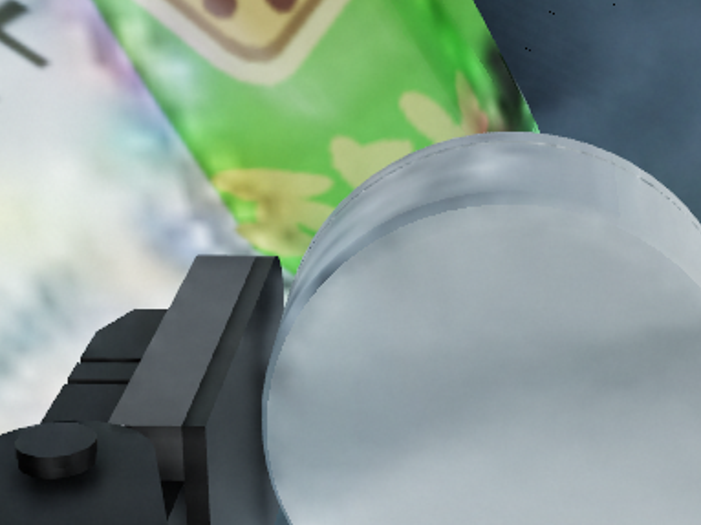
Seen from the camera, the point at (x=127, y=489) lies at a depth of 11.3 centimeters.
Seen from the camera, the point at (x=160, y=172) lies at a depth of 24.9 centimeters.
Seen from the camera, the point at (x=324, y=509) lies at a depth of 14.9 centimeters.
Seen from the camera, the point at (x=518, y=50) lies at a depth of 29.0 centimeters.
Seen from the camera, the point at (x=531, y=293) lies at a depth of 14.1 centimeters.
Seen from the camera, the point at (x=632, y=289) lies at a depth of 14.0 centimeters.
